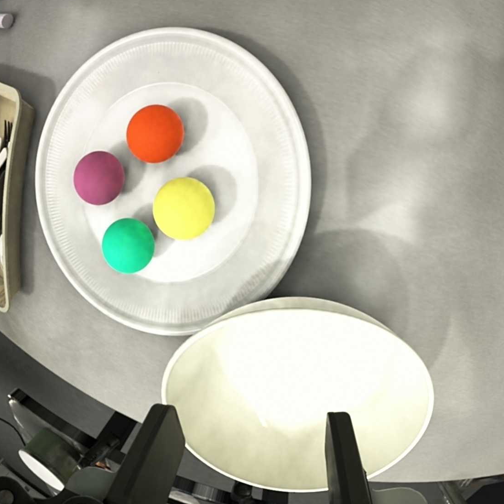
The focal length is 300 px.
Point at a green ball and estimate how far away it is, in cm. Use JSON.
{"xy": [118, 245], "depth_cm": 17.3}
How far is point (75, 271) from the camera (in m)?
0.20
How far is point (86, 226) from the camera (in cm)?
21.1
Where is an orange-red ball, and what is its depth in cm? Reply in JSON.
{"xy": [160, 136], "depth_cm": 16.4}
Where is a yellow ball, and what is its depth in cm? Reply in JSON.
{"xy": [184, 219], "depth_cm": 16.9}
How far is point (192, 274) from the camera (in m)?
0.22
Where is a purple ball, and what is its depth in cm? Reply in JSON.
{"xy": [101, 175], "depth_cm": 17.0}
